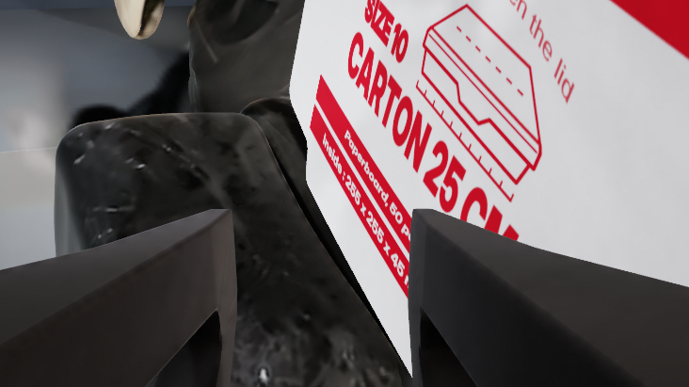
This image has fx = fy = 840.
Looking through the camera, the point at (162,360) is about 6.8 cm away.
The depth of the point at (392,282) is 46.8 cm.
Of the point at (544,201) and the point at (272,295), nearest the camera position is the point at (544,201).
The point at (200,42) and the point at (610,234) differ in depth, and the closer of them is the point at (610,234).
The point at (200,42) and the point at (272,295) are 123.0 cm apart.
Looking through the camera, the point at (492,221) is about 37.5 cm away.
